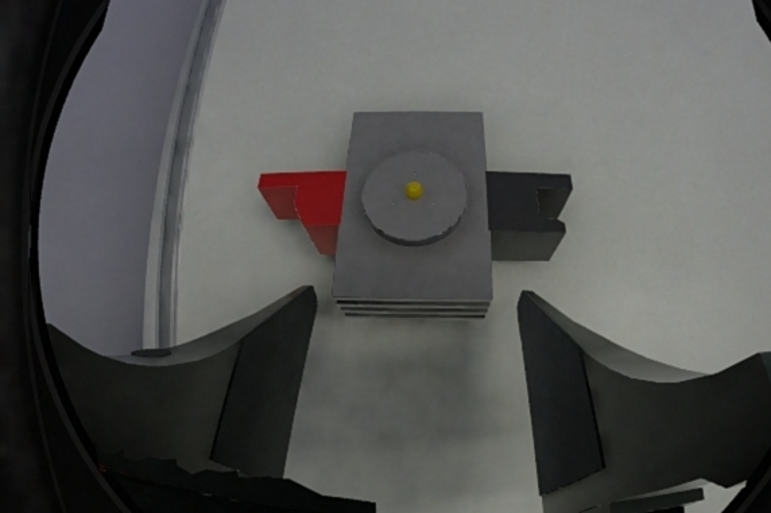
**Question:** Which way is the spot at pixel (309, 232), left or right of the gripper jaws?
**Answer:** Left.

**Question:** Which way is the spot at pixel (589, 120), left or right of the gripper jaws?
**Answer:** Right.

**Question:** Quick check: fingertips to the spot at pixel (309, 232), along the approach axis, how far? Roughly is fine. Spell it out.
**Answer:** Two centimetres.

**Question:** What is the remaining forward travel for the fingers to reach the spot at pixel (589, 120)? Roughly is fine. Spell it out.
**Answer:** Nine centimetres.

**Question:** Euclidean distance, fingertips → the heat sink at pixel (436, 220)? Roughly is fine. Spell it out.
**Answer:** Two centimetres.

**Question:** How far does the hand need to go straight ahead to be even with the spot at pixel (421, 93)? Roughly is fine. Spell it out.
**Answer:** Ten centimetres.

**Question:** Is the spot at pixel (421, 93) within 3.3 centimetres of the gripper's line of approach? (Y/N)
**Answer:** Y.

